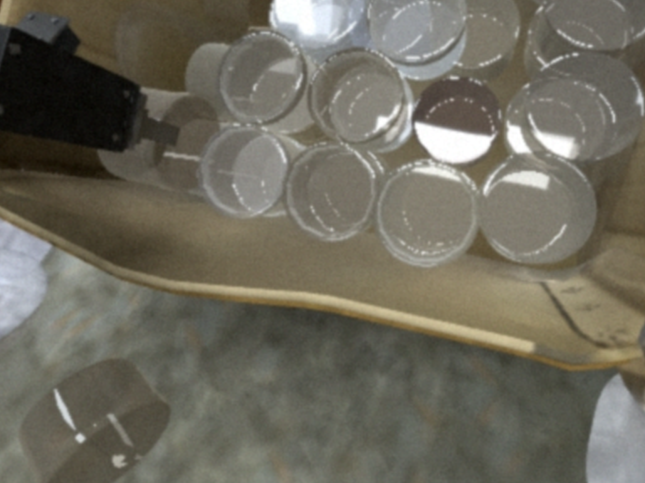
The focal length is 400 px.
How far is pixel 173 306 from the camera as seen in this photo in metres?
0.52

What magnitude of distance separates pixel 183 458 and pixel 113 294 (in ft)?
0.68

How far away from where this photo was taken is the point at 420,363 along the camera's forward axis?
422 mm

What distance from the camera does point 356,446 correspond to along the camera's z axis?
1.342 feet

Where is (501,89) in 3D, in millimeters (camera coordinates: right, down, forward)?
(221, -184, 417)

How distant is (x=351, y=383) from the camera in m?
0.43

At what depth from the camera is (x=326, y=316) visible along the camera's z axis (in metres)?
0.47

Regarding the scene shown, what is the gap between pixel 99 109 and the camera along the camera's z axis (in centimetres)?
23.7

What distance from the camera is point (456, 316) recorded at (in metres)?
0.23

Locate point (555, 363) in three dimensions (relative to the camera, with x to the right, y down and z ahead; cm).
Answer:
(12.4, 5.8, 20.1)

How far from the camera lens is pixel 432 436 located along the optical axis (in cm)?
39.4

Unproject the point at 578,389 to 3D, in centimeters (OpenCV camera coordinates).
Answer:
(25.2, 13.3, 37.3)

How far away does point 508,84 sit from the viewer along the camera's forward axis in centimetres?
41.4
